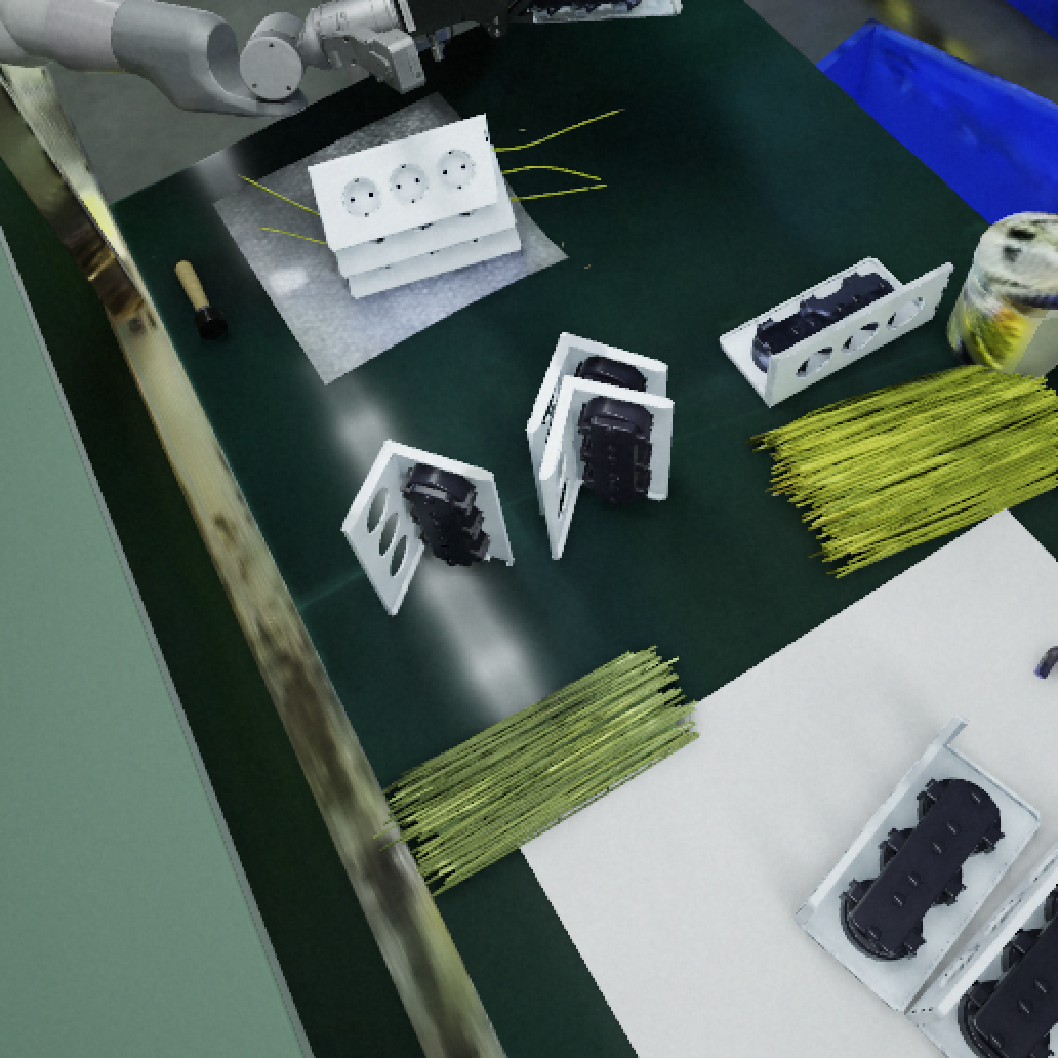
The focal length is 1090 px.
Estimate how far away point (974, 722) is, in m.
0.84
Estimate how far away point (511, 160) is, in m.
1.22
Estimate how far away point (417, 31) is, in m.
0.99
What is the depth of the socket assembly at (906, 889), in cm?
81.4
